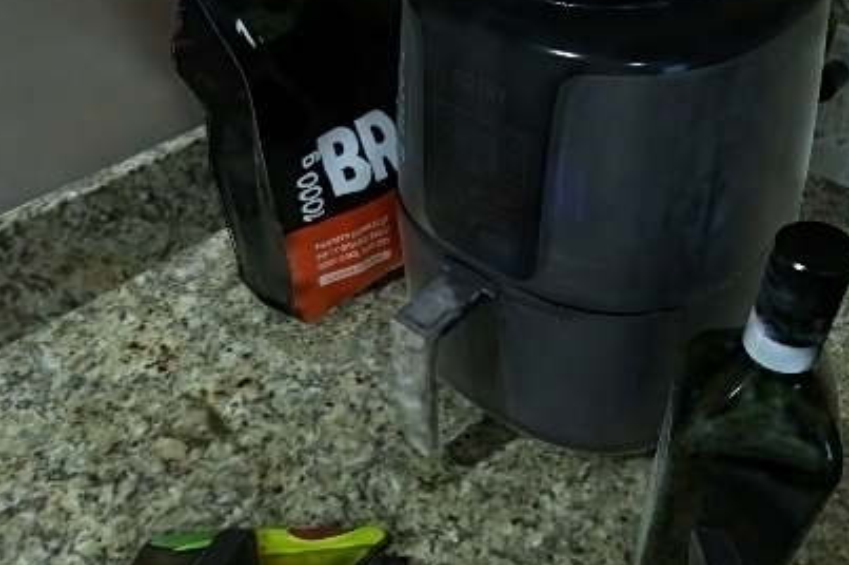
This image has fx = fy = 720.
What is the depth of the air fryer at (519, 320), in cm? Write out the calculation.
Physical size ≈ 17.4 cm
Opposite edges: (392, 317), (678, 326)
Apparent size = sqrt((678 - 392)^2 + (326 - 317)^2) = 286 px
Distance = focal length * physical size / apparent size = 720 * 17.4 / 286 = 43.8 cm
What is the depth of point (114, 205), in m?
0.65
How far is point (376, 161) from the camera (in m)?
0.60
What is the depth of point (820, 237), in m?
0.27
